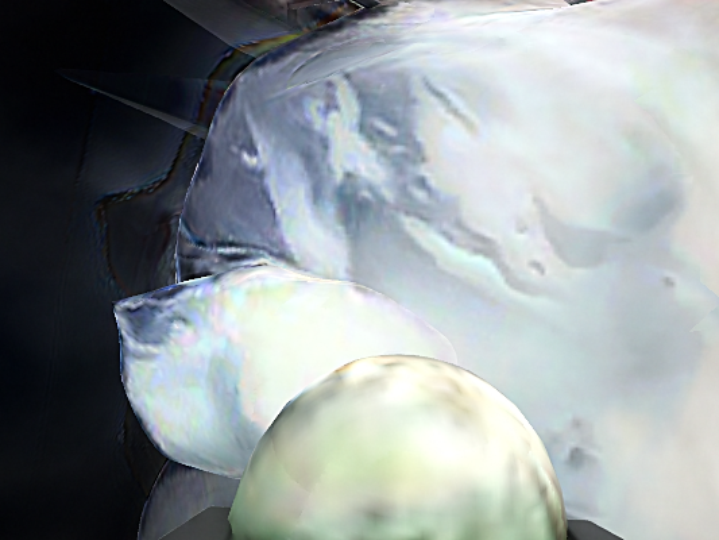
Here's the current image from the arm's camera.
What's the depth of the spot at 684,127 in this frame? Answer in cm. Leave out the unit.
19.1

Say which is more distant from the camera: the spot at 486,428 or the spot at 432,49.
spot at 432,49

What's the camera depth reading for the spot at 138,378? Answer in cm. Leave out the unit.
20.8

Range to the spot at 439,92? Answer in cm. Leave out the unit.
19.8

How much extra distance from the camera does the spot at 605,153 have compared with the spot at 480,432? Answer in cm. Leave out the unit.
9.7

Length of the straight line joining the spot at 480,432 and the spot at 486,428? Answer in cm. Leave out the unit.
0.1

